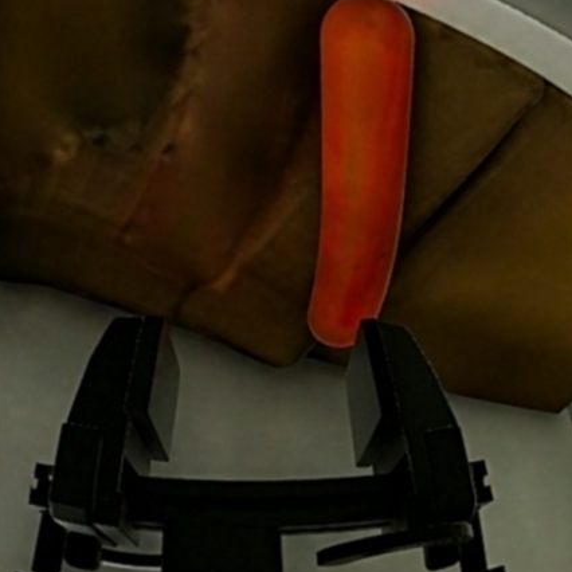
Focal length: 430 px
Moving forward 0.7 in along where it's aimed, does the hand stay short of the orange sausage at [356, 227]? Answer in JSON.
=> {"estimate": true}
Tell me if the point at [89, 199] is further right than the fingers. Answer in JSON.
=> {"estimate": false}
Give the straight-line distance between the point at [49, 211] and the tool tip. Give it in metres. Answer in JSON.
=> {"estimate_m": 0.101}
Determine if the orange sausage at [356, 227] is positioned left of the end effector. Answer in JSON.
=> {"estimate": false}
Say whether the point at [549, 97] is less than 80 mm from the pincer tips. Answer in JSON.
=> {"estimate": false}
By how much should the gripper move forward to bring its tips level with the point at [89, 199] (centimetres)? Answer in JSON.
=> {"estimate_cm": 5.7}
